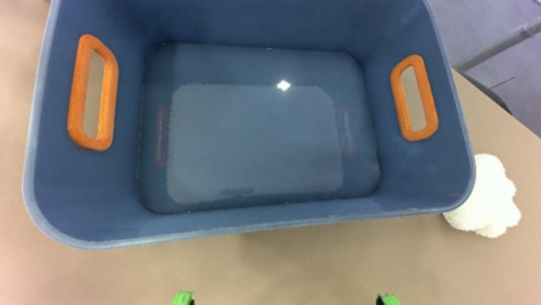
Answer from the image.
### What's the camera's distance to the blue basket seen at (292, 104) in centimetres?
21.8 centimetres

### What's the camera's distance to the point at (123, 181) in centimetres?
16.0 centimetres

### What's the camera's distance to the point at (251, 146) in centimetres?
20.0 centimetres

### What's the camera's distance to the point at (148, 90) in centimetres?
19.7 centimetres

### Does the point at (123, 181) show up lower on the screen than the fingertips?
No

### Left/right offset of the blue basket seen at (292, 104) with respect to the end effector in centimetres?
Right by 1.9 centimetres

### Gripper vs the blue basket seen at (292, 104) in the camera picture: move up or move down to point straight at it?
Up

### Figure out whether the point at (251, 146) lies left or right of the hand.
Left

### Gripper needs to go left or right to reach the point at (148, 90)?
Left

